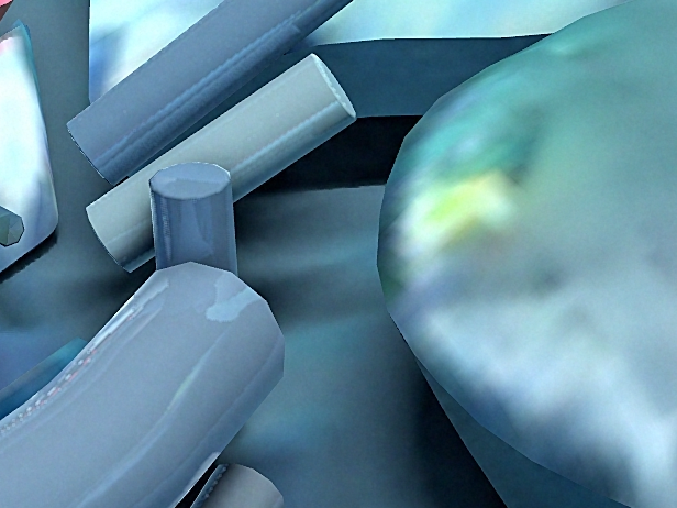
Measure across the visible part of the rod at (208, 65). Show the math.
Physical size ≈ 1.1 cm
Endpoints: (183, 33), (230, 94)
Size in pixels = √((230 − 183)² + (94 − 33)²) = 77 px
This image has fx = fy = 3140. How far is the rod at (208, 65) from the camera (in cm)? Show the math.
Distance = focal length × physical size / size in pixels = 3140 × 1.1 / 77 = 44.9 cm
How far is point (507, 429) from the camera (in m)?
0.412
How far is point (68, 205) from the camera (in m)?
0.506
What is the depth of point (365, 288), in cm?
48.6
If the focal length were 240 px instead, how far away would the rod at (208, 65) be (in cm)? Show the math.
Distance = focal length × physical size / size in pixels = 240 × 1.1 / 77 = 3.4 cm
